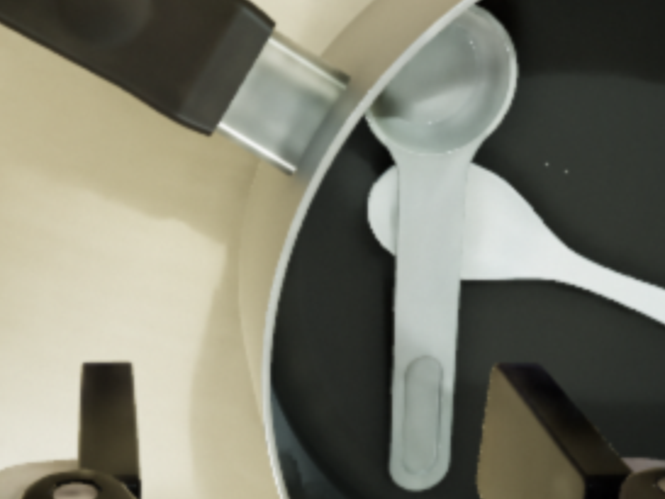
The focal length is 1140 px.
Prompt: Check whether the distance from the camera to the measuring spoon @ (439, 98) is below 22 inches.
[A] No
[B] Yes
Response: [B]

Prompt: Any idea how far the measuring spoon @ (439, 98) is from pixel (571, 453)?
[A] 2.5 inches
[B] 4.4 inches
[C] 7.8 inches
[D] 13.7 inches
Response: [C]

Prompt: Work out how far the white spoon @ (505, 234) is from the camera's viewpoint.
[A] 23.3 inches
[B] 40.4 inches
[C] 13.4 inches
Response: [C]

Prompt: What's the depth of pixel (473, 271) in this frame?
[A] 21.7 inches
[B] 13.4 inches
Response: [B]

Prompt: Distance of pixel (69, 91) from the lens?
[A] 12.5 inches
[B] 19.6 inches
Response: [A]

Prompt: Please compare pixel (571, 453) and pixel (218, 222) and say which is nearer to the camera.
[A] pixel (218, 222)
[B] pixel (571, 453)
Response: [B]

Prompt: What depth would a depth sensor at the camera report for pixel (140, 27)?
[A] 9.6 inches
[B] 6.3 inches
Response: [A]

